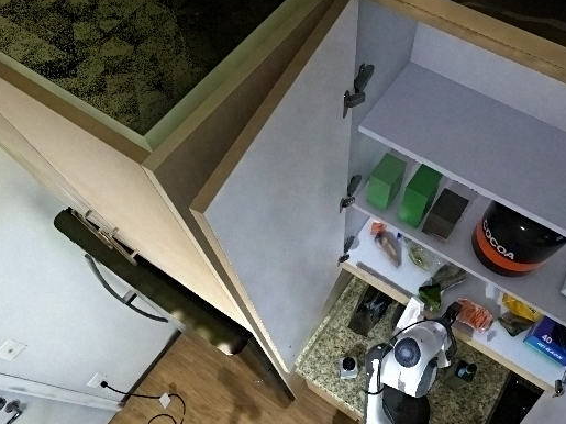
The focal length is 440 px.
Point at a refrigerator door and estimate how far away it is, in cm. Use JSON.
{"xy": [210, 330], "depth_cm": 123.4}
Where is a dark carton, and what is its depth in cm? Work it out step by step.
Location: (436, 226)
Opposite edges: (432, 237), (456, 194)
Apparent size = √((456 - 432)² + (237 - 194)²) = 49 px
True size ≈ 13.2 cm
Distance = focal length × true size / apparent size = 440 × 13.2 / 49 = 118.5 cm
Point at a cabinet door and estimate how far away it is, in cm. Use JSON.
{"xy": [283, 249], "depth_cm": 78.4}
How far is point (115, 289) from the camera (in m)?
2.114
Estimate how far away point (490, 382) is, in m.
1.958
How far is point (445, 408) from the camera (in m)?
1.915
